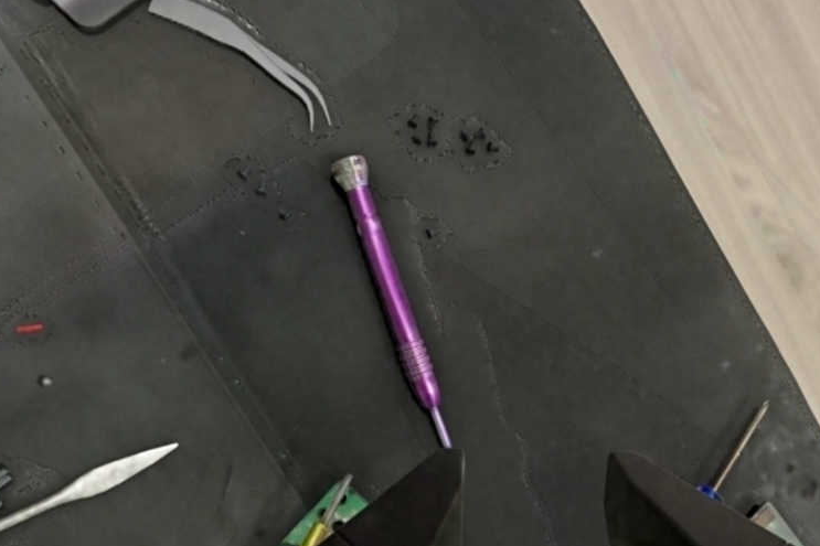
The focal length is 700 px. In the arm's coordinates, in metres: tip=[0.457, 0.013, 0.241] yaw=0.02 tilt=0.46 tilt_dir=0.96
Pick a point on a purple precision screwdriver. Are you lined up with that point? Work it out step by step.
Purple precision screwdriver: at (370, 224)
Where the gripper would land: (379, 418)
Gap right in the image ≈ -0.009 m
Gap up in the image ≈ 0.071 m
Image right, in the arm's axes = (cos(yaw), sin(yaw)) = (cos(0.02), sin(0.02)) = (1.000, 0.020)
Image up, in the arm's axes = (-sin(yaw), cos(yaw)) = (-0.020, 1.000)
Move = gap right × image right + gap up × image up = -0.009 × (1.000, 0.020) + 0.071 × (-0.020, 1.000) = (-0.010, 0.071) m
New position = tip + move = (0.457, 0.013) + (-0.010, 0.071) = (0.447, 0.084) m
Distance to move = √((-0.010)² + 0.071²) = 0.072 m
Lined up (within 0.02 m)? 0.072 ≥ 0.02, so no
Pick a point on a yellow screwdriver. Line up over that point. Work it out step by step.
Yellow screwdriver: at (319, 534)
Where the gripper would land: (379, 418)
Gap right in the image ≈ -0.023 m
Gap up in the image ≈ -0.037 m
Image right, in the arm's axes = (cos(yaw), sin(yaw)) = (cos(0.02), sin(0.02)) = (1.000, 0.020)
Image up, in the arm's axes = (-sin(yaw), cos(yaw)) = (-0.020, 1.000)
Move = gap right × image right + gap up × image up = -0.023 × (1.000, 0.020) + (-0.037) × (-0.020, 1.000) = (-0.022, -0.037) m
New position = tip + move = (0.457, 0.013) + (-0.022, -0.037) = (0.435, -0.024) m
Distance to move = √((-0.022)² + (-0.037)²) = 0.043 m
Lined up before the move (within 0.02 m)? 0.043 ≥ 0.02, so no
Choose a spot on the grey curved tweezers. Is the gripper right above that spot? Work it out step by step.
Grey curved tweezers: at (168, 10)
Where the gripper would land: (379, 418)
Gap right in the image ≈ -0.083 m
Gap up in the image ≈ 0.146 m
Image right, in the arm's axes = (cos(yaw), sin(yaw)) = (cos(0.02), sin(0.02)) = (1.000, 0.020)
Image up, in the arm's axes = (-sin(yaw), cos(yaw)) = (-0.020, 1.000)
Move = gap right × image right + gap up × image up = -0.083 × (1.000, 0.020) + 0.146 × (-0.020, 1.000) = (-0.086, 0.144) m
New position = tip + move = (0.457, 0.013) + (-0.086, 0.144) = (0.371, 0.157) m
Distance to move = √((-0.086)² + 0.144²) = 0.168 m
Lined up (within 0.02 m)? 0.168 ≥ 0.02, so no
